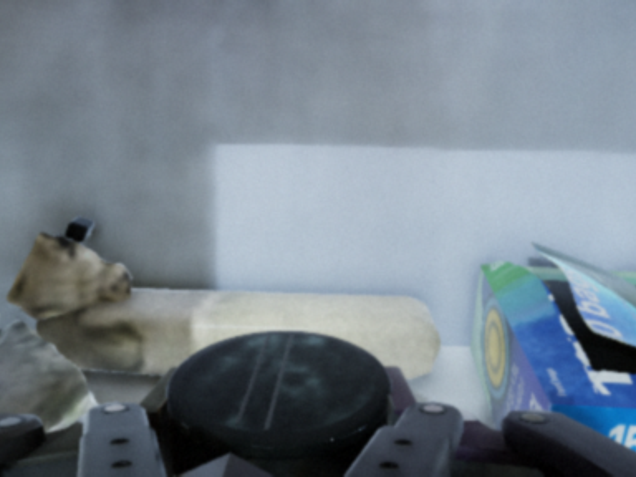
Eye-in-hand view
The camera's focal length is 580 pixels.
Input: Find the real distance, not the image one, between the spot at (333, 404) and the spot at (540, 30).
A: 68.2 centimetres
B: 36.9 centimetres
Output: B: 36.9 centimetres
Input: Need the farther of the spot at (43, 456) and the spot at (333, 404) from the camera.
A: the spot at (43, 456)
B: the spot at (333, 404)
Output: B: the spot at (333, 404)
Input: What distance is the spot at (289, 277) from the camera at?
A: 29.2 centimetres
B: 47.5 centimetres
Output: B: 47.5 centimetres
